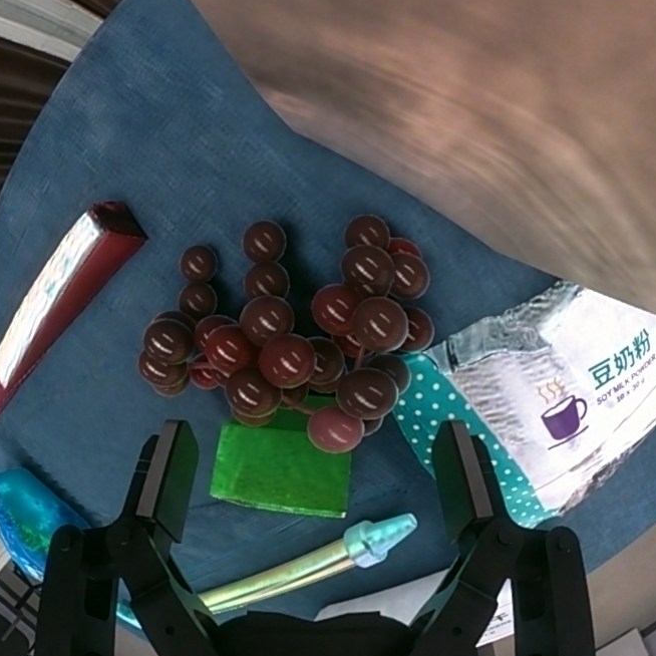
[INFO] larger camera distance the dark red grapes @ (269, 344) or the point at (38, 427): the point at (38, 427)
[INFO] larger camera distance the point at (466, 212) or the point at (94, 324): the point at (94, 324)
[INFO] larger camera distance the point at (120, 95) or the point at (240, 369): the point at (120, 95)
